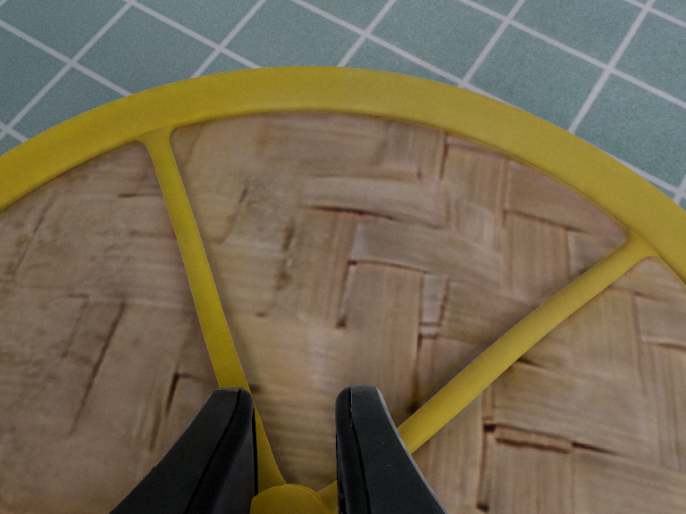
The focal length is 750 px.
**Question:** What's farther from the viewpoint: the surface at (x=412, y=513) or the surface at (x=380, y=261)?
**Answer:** the surface at (x=380, y=261)

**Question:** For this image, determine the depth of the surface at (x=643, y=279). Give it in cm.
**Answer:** 15.6 centimetres

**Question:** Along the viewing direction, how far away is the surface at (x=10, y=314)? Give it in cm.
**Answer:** 14.7 centimetres

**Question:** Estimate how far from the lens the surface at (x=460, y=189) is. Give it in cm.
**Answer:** 16.2 centimetres

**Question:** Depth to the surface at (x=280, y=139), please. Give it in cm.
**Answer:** 16.9 centimetres

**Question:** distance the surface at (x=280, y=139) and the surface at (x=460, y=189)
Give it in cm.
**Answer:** 4.2 centimetres

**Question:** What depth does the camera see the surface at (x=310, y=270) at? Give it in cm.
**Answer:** 14.3 centimetres

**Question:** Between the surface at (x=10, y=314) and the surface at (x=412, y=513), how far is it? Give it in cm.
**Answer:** 10.2 centimetres

